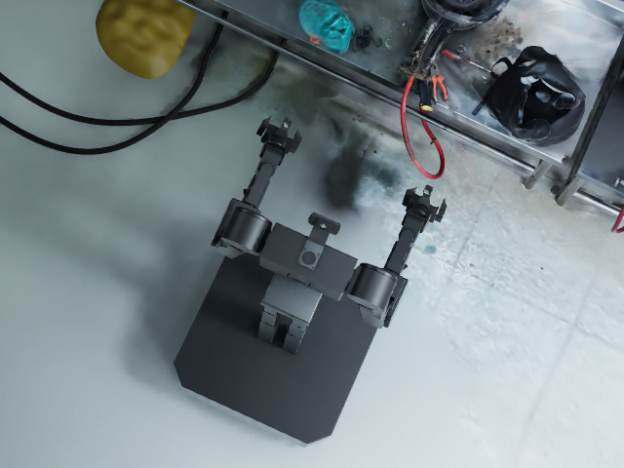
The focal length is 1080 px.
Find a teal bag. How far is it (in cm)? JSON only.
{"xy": [336, 29], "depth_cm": 387.8}
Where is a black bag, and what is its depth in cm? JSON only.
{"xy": [524, 99], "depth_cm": 368.7}
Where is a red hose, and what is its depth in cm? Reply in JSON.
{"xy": [431, 177], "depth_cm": 398.9}
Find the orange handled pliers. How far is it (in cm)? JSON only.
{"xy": [436, 73], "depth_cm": 389.0}
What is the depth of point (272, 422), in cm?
375.4
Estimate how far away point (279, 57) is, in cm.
436.0
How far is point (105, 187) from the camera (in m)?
4.17
